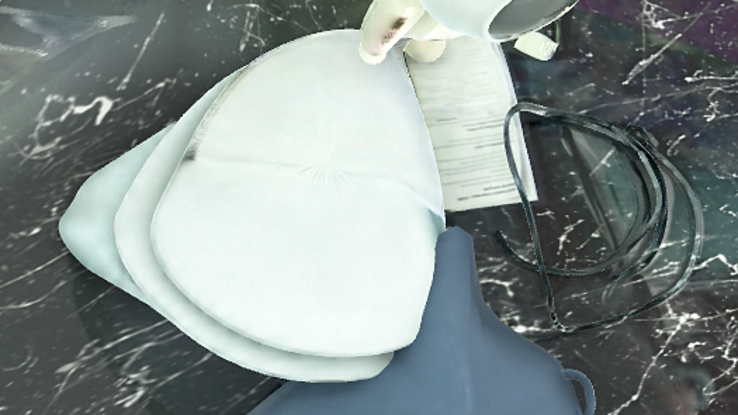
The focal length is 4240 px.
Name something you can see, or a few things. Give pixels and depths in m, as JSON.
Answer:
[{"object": "black cable coil", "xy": [643, 263], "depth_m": 2.216}]

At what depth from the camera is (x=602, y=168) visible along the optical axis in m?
2.228

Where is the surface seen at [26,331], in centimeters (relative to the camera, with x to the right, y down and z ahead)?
(-17.0, 6.1, 211.1)

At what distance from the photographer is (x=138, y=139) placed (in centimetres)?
215.7

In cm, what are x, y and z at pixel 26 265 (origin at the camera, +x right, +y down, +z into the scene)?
(-17.1, 2.9, 212.1)

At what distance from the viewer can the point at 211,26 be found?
218.6 centimetres

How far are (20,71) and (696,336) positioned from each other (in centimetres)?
38.0

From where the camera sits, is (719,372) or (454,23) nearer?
(454,23)

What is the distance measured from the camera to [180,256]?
81.62 inches

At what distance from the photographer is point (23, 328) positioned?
2111 millimetres

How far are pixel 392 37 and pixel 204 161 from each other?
0.112 m

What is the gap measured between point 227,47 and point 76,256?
0.142 m

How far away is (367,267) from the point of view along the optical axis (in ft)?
6.832

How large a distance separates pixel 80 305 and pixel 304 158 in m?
0.134

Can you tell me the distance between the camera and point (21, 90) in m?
2.146

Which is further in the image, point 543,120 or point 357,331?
point 543,120

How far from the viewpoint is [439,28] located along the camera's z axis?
2121 mm
